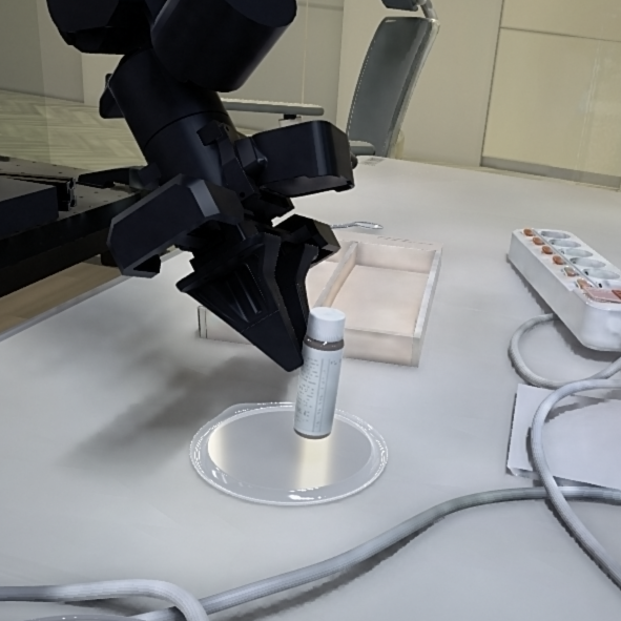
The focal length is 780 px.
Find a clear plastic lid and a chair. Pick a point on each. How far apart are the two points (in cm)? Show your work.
Clear plastic lid: at (244, 463), depth ~ 46.3 cm
Chair: at (385, 68), depth ~ 215.3 cm
Gap in the image plane ~ 88.1 cm
Depth gap = 215.3 - 46.3 = 169.0 cm
Distance = sqrt(gap in the image plane**2 + depth gap**2) = sqrt(88.1**2 + 169.0**2) = 190.6 cm
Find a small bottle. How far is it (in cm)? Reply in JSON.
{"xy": [312, 391], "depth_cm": 45.4}
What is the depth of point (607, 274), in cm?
78.4
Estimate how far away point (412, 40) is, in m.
2.036
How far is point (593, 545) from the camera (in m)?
0.423
